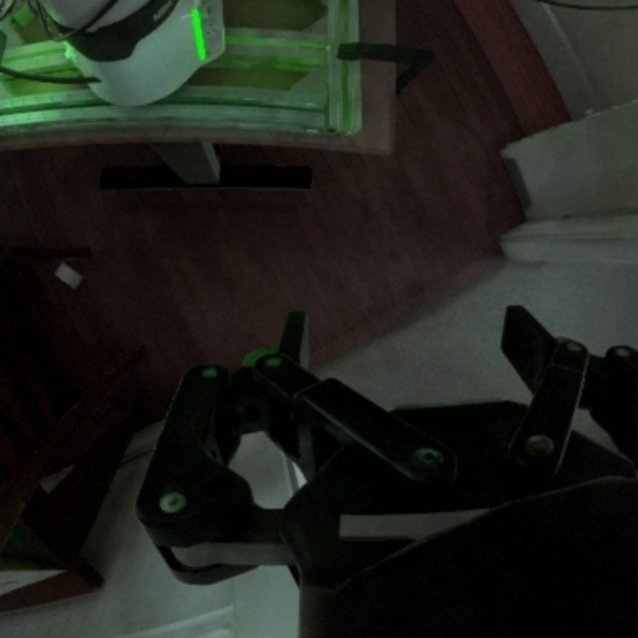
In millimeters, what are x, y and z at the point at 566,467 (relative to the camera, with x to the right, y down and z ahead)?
(53, 34, 71)

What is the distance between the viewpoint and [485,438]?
0.276 feet

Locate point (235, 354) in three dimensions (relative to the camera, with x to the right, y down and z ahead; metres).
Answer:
(-0.264, 0.113, 1.229)

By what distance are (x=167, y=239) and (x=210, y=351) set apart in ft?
1.215

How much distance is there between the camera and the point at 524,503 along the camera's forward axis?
3.9cm

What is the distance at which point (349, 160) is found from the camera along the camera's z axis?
1.195 m

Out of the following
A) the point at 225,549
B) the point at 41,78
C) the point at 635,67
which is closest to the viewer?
the point at 225,549

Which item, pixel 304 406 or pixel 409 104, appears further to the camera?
pixel 409 104

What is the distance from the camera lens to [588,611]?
0.024 m

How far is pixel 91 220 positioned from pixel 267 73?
946 mm

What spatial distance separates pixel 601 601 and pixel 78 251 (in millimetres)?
1271

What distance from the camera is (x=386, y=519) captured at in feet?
0.215

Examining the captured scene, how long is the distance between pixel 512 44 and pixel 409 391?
1473 mm

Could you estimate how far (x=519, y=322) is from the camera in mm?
141

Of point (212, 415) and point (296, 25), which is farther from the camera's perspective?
point (296, 25)

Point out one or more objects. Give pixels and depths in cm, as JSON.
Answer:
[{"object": "wooden chair", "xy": [18, 373], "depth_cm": 54.2}]

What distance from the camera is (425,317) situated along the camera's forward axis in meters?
1.315

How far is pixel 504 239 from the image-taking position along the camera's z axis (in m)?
1.304
